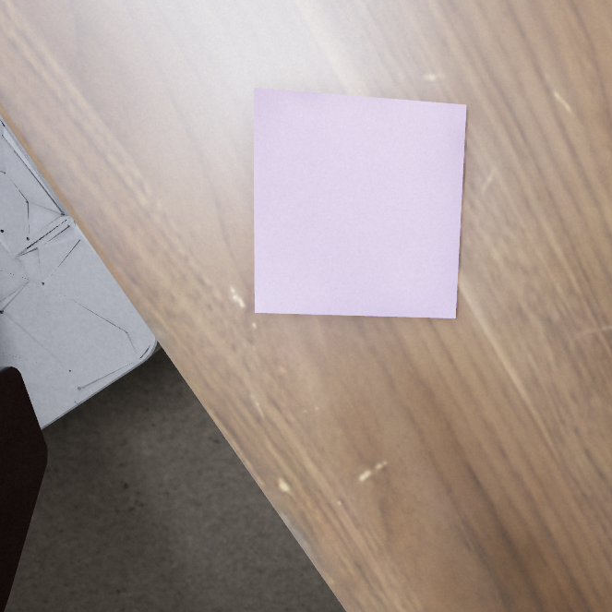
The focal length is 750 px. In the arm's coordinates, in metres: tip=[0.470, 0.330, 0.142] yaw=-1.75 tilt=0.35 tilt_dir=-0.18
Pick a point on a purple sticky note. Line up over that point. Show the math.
Purple sticky note: pixel (361, 181)
Spot straight below the gripper: (383, 230)
Error right in the picture: about -0.008 m
Error up in the picture: about 0.017 m
Picture right, in the arm's axes = (cos(yaw), sin(yaw)) = (cos(-1.75), sin(-1.75)) = (-0.178, -0.984)
Picture up, in the arm's axes = (-sin(yaw), cos(yaw)) = (0.984, -0.178)
Move = error right * picture right + error up * picture up = -0.008 * (-0.178, -0.984) + 0.017 * (0.984, -0.178) = (0.018, 0.005) m
Goal = tip + move = (0.470, 0.330) + (0.018, 0.005) = (0.488, 0.335) m
Length of the move = sqrt(0.018^2 + 0.005^2) = 0.019 m
Lined up before moving (within 0.02 m)? 0.019 < 0.02, so yes
